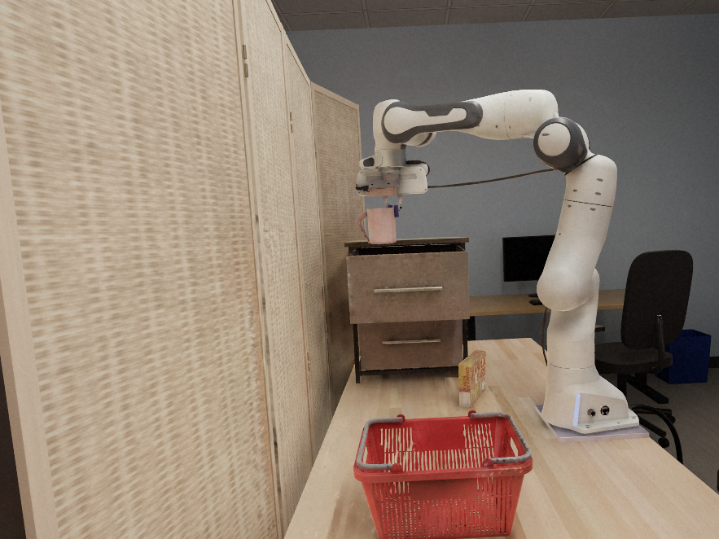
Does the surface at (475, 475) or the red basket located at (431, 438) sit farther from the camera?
red basket located at (431, 438)

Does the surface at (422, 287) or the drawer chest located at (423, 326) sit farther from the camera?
drawer chest located at (423, 326)

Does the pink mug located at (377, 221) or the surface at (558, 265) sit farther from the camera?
pink mug located at (377, 221)

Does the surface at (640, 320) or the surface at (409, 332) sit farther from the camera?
surface at (640, 320)

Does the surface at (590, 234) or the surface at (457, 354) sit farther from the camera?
surface at (457, 354)

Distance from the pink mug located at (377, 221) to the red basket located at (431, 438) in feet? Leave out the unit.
2.1

